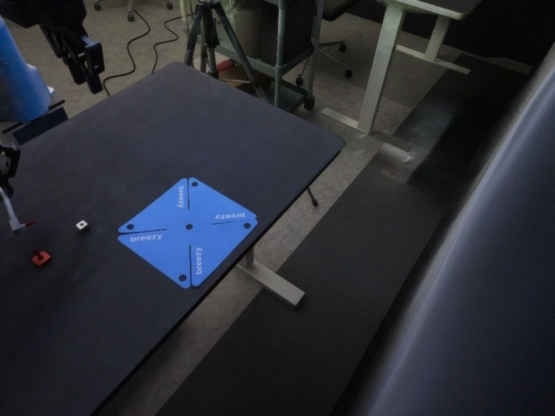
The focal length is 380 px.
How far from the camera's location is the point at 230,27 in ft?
4.06

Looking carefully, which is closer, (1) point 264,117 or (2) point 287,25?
(1) point 264,117

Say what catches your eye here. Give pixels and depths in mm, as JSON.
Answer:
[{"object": "blue square mat", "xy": [204, 212], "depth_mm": 784}, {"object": "desk", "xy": [455, 11], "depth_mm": 1500}, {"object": "cart", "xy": [293, 100], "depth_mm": 2217}, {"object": "light stand", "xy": [209, 36], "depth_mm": 1256}, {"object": "white stick", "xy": [16, 230], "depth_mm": 654}]

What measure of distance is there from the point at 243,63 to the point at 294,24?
59.9 cm

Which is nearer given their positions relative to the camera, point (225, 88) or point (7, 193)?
point (7, 193)

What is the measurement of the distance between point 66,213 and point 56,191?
0.235 feet

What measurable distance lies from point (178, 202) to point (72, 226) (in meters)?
0.21

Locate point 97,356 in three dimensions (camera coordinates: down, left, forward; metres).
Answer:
(0.232, 0.281, 0.594)

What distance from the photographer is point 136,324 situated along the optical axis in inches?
24.75

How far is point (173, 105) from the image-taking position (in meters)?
1.01

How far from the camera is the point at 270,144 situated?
36.63 inches

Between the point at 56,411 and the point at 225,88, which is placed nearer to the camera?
the point at 56,411

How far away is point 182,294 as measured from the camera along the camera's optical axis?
26.25 inches

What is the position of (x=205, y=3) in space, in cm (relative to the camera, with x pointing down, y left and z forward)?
(-63.1, 22.2, 117.4)

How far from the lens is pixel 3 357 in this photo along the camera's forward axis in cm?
58.7

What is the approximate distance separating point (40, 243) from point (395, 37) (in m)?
1.68

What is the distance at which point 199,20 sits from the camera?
3.902 ft

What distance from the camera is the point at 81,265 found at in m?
0.69
